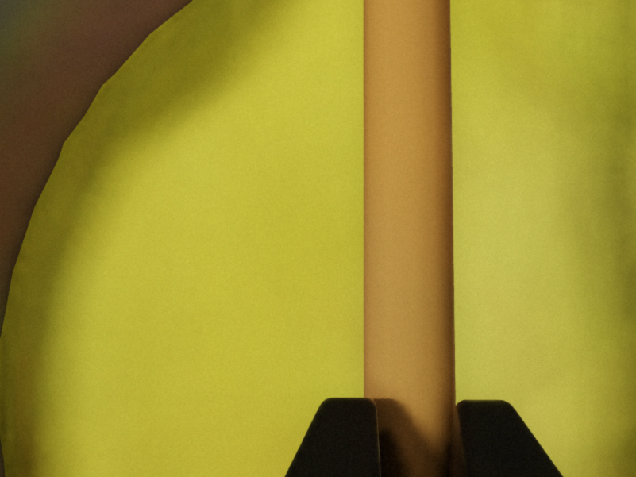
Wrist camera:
### Compute the depth of the spot at pixel (110, 109) in camera coordinates.
146 millimeters.

### What depth does the camera see the spot at pixel (560, 64) at?
150 millimeters.

### Compute the depth of the spot at pixel (228, 454) in camera coordinates.
147 millimeters.

### I'm wondering how far the spot at pixel (213, 370) is from the spot at pixel (93, 66).
40 millimeters.

### Estimate depth: the spot at pixel (93, 66).
143 millimeters.

### Is the spot at pixel (213, 370) at less than 300 millimeters from the camera? True or false?
True.

### Between the spot at pixel (391, 233) and the spot at pixel (360, 132), which is at greater depth?
The spot at pixel (360, 132).

### What's the 3D distance the spot at pixel (228, 454) to the spot at pixel (110, 109)?
44 millimeters.

